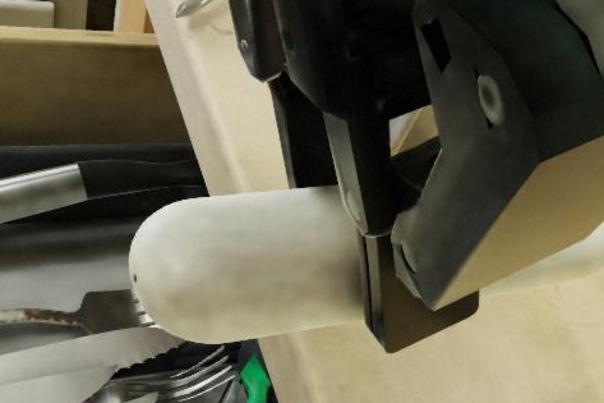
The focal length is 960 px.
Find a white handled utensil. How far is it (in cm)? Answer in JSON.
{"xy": [210, 264], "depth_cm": 16.6}
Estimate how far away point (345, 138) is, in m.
0.136
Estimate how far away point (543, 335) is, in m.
0.303
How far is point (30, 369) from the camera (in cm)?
43.4
